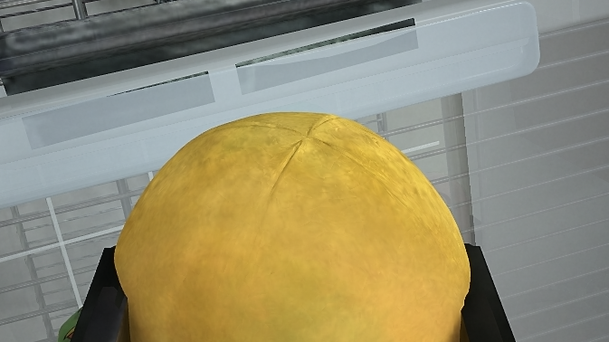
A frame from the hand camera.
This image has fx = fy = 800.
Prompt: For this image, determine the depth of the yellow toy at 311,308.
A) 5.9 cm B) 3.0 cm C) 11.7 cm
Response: C)

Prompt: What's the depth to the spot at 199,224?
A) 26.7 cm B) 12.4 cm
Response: B)

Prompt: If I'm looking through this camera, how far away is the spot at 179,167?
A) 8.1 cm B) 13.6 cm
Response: B)

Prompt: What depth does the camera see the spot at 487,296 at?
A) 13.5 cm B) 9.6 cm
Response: A)

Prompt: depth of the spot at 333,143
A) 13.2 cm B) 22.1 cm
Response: A)

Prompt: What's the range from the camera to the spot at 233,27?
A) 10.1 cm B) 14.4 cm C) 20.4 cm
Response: C)

